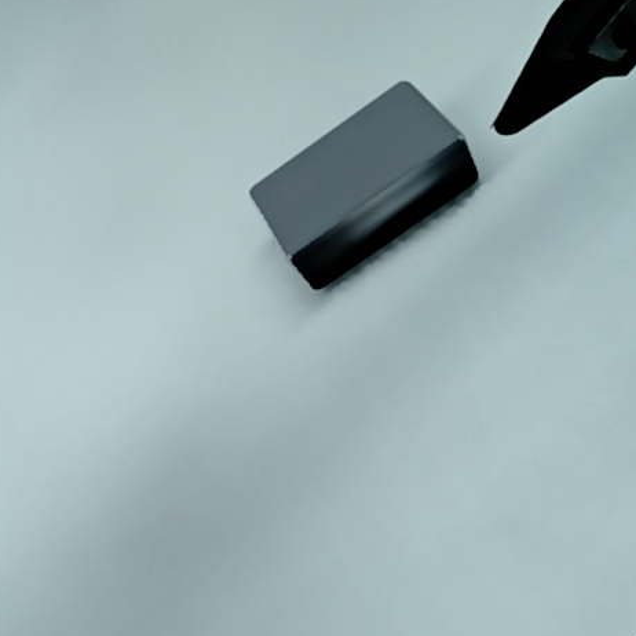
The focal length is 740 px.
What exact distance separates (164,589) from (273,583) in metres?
0.053

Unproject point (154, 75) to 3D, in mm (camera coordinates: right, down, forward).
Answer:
(-119, -177, 533)

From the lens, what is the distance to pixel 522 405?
0.296 meters

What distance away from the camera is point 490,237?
341 mm

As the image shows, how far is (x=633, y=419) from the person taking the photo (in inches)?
10.84

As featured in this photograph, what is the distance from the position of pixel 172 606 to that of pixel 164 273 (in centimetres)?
18.4

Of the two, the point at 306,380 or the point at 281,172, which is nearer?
the point at 306,380

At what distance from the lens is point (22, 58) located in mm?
640

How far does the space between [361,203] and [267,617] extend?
0.593 ft

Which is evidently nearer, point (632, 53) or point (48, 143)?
point (632, 53)

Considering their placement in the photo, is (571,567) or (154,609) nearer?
(571,567)

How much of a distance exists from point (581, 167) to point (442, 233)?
6.9cm

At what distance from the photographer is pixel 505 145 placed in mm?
364

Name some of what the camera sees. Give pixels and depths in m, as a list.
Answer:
- small grey box (347, 200): 0.341 m

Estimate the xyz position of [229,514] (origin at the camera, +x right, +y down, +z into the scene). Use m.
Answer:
(-0.039, 0.086, 0.327)

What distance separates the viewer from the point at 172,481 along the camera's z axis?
34.9 centimetres

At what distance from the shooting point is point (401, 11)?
44.9 centimetres

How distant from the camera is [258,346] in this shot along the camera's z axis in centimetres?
36.7
